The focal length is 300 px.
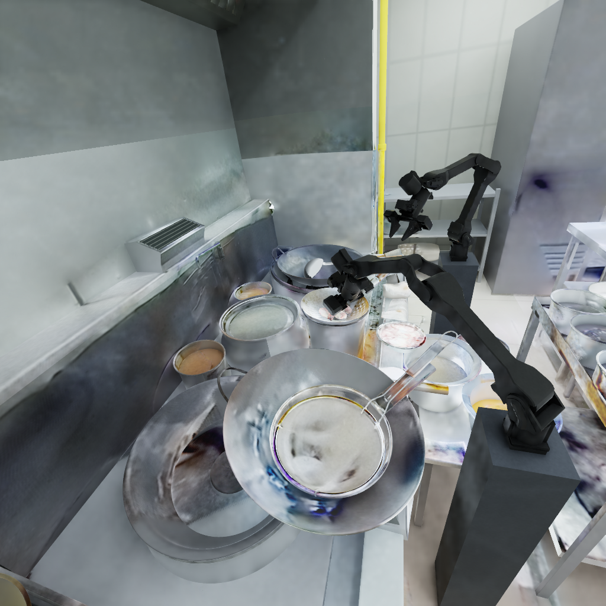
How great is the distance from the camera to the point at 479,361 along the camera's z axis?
1.10 m

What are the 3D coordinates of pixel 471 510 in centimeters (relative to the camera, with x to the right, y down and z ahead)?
(39.9, 49.0, 70.7)

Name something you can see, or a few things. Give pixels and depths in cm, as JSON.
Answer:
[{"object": "mesh strainer", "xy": [335, 466], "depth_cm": 65.2}]

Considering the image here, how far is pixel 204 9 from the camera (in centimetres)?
115.6

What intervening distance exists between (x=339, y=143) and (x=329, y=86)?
24.5 centimetres

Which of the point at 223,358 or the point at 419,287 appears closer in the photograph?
the point at 419,287

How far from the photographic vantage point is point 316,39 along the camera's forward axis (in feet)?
4.39

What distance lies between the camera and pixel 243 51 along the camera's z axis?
4.693ft

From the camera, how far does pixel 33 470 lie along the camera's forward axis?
2.130 ft

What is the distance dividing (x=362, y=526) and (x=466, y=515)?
0.42 metres

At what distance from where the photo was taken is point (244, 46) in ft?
4.66

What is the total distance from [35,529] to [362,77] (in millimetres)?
1897

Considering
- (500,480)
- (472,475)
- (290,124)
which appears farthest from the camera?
(290,124)

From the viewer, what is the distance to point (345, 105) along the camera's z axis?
1442 mm

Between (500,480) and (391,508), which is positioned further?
(500,480)

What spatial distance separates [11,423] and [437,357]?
1.34 meters

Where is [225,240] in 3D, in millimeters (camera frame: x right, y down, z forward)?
(-349, -280, 1345)

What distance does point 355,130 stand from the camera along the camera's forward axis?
149.0cm
